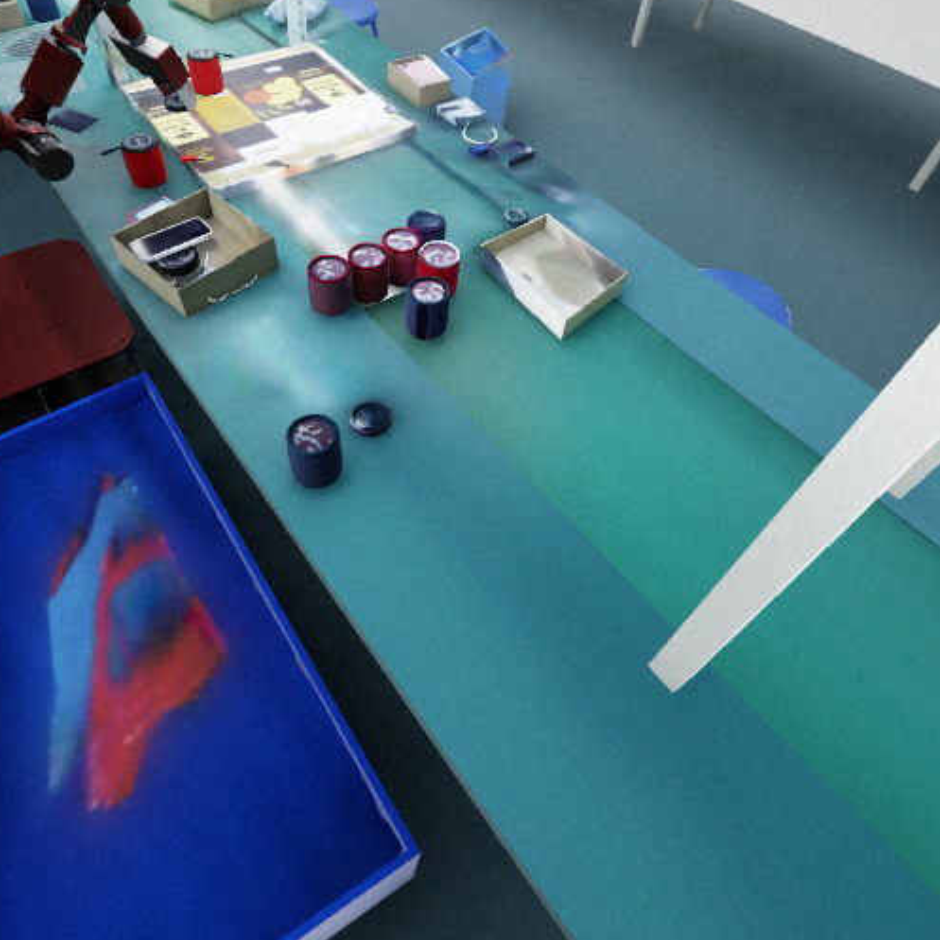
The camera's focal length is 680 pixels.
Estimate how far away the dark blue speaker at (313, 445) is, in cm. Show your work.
Actual span ~ 10.6 cm
Endpoints: (313, 414), (313, 487)
Span in pixels = 487 - 414 = 73 px
Distance from the camera = focal length * actual span / span in pixels = 680 * 10.6 / 73 = 98.7 cm
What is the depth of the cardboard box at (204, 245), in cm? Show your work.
Actual span ~ 23.3 cm
Endpoints: (141, 280), (252, 219)
Span in pixels = sqrt((252 - 141)**2 + (280 - 219)**2) = 127 px
Distance from the camera = focal length * actual span / span in pixels = 680 * 23.3 / 127 = 124.8 cm
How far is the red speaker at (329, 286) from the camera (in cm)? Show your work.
Actual span ~ 11.0 cm
Endpoints: (329, 255), (329, 317)
Span in pixels = 317 - 255 = 62 px
Distance from the camera = focal length * actual span / span in pixels = 680 * 11.0 / 62 = 120.6 cm
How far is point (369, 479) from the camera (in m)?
1.018
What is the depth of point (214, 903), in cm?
104.7
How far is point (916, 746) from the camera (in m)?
0.825
